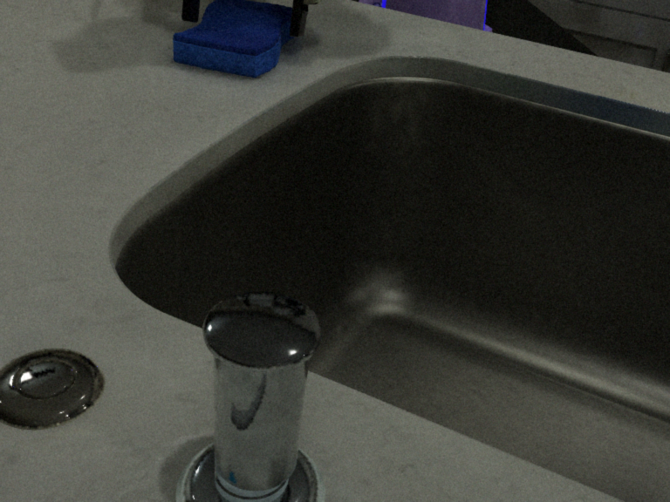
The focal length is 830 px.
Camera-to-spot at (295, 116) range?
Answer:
631 mm
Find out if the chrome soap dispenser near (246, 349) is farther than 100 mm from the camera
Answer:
yes
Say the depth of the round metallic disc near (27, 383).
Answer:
334 mm
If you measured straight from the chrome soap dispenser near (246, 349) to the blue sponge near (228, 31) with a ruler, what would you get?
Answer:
449 mm
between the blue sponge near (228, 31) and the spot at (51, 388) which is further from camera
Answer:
the blue sponge near (228, 31)
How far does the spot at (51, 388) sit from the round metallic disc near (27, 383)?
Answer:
10 mm
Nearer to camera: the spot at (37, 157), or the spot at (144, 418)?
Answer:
the spot at (144, 418)
